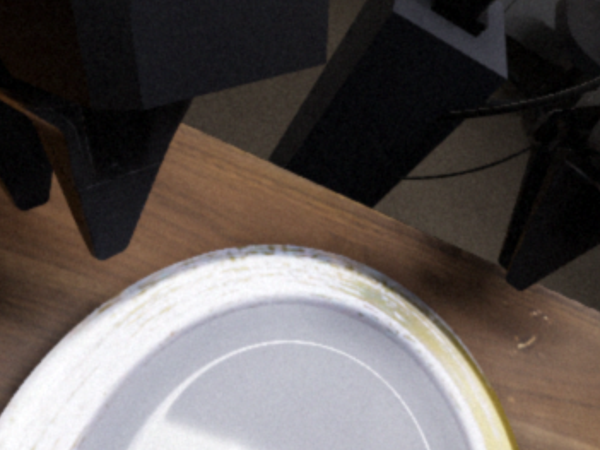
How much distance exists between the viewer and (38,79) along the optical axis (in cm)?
9.3

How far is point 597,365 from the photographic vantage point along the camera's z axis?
1.149 ft

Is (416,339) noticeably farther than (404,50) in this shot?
No

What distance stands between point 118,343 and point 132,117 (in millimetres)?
111

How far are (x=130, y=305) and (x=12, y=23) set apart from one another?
0.156 metres

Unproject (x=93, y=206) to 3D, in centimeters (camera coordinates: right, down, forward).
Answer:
(-6.0, -0.6, 15.6)

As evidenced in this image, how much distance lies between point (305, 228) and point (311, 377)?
0.291ft

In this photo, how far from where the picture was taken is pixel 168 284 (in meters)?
0.239

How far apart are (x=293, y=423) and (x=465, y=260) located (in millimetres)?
173

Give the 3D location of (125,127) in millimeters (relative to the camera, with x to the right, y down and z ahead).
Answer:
(-49, -28, 151)

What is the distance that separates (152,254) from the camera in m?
0.262

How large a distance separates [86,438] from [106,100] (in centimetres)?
16.6

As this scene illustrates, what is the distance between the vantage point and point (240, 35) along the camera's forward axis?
9.6cm

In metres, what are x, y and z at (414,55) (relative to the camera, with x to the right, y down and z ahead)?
(0.119, -0.173, 0.493)

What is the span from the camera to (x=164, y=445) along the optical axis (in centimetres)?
22.3

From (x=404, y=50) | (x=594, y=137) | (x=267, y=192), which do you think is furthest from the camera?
(x=404, y=50)

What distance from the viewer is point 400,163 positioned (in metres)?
0.628

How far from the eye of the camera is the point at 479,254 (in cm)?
161.1

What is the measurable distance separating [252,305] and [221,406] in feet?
0.160

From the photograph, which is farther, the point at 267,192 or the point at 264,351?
the point at 267,192

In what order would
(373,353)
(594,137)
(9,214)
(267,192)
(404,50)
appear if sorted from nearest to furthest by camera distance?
(594,137) < (9,214) < (373,353) < (267,192) < (404,50)

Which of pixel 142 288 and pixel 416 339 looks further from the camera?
pixel 416 339

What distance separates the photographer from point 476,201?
1.728 meters
